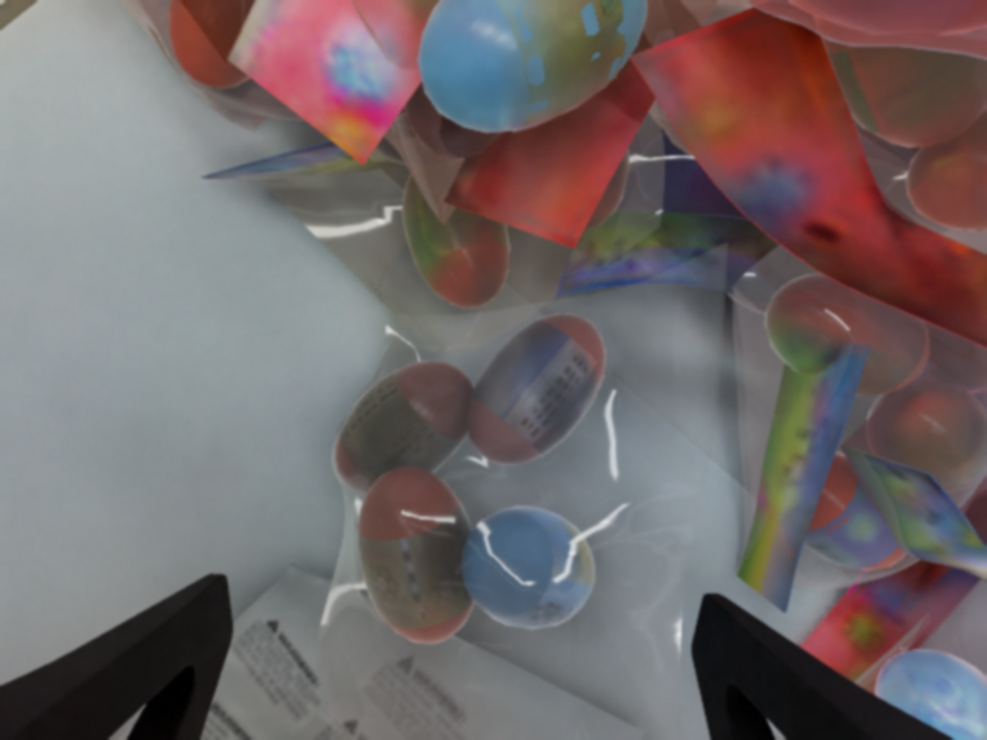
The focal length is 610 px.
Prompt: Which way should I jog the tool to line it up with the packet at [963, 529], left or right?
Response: right

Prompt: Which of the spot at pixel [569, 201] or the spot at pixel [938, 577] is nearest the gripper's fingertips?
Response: the spot at pixel [569, 201]

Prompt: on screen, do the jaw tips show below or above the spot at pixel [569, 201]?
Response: below

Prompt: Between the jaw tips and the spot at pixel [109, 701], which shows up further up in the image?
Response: the jaw tips

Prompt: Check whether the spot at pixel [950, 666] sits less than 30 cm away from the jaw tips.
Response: yes

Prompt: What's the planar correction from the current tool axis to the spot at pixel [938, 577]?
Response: 13.5 cm to the right; 4.0 cm down

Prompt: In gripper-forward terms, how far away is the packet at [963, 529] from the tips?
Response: 3.0 cm

